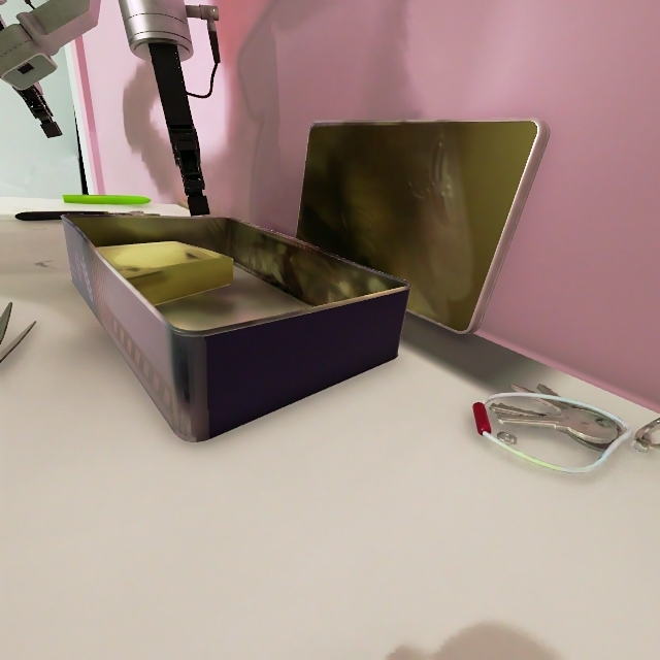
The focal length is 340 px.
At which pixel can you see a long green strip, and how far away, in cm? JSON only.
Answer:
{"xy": [134, 201], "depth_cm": 62.5}

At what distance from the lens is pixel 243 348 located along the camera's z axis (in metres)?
0.127

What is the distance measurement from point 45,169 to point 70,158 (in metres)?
0.129

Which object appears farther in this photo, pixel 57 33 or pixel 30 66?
pixel 30 66

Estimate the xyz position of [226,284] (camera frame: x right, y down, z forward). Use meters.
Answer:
(-0.079, -0.035, 0.260)

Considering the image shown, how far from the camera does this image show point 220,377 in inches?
4.92

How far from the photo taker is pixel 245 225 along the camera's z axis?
321 millimetres

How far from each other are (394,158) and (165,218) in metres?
0.201

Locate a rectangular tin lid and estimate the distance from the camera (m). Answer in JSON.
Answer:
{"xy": [454, 231], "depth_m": 0.246}

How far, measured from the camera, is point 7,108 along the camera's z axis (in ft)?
5.114

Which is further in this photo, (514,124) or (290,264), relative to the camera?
(290,264)

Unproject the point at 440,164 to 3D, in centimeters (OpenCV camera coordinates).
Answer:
(8.0, -12.0, 24.7)

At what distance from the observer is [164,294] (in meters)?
0.230

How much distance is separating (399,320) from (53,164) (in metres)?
2.264

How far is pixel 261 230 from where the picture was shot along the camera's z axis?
0.994ft

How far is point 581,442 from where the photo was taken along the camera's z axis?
0.158m

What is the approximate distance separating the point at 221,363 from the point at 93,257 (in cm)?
12.3

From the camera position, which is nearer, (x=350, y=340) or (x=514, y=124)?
(x=350, y=340)

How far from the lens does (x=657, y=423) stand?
0.510 ft
